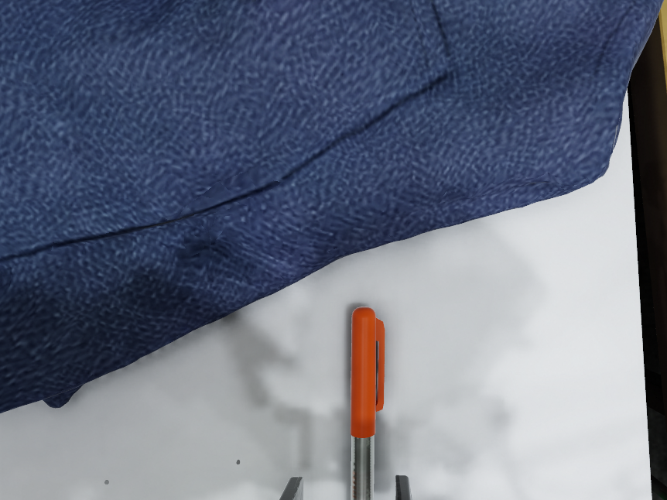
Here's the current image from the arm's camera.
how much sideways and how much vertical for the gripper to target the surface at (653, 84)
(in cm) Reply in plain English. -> The alignment correction needed for the surface at (653, 84) in the gripper frame is 16.7cm right and 21.4cm up.
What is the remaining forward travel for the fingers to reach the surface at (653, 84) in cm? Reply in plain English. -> The approach depth from the fingertips to the surface at (653, 84) is about 1.6cm.
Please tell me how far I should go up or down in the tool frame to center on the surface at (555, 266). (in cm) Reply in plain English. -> Measured in the wrist cam image, the surface at (555, 266)'s vertical distance from the end effector's aim line is 11.1cm up.
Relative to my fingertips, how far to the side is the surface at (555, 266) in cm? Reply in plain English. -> Measured sideways from the fingers, the position of the surface at (555, 266) is 10.8cm right.
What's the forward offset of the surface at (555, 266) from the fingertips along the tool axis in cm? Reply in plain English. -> Only counting the approach direction, the surface at (555, 266) is forward of the fingertip plane by 1.3cm.
